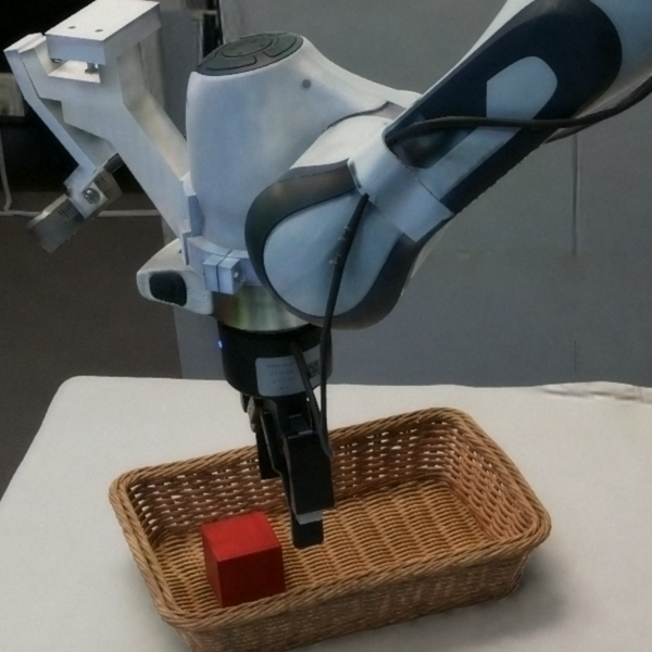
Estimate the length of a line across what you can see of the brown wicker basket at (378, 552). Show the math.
Physical span ≈ 29.6 cm
Opposite edges: (141, 574), (534, 493)
Span in the image = √((534 - 141)² + (574 - 493)²) = 401 px
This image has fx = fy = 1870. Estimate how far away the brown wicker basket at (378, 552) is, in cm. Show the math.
Distance = focal length × physical span / span in the image = 1870 × 29.6 / 401 = 138.0 cm
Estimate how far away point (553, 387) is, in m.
1.64
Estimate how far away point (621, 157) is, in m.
2.14
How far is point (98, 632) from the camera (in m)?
1.39
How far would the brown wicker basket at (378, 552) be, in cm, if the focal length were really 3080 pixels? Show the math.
Distance = focal length × physical span / span in the image = 3080 × 29.6 / 401 = 227.4 cm
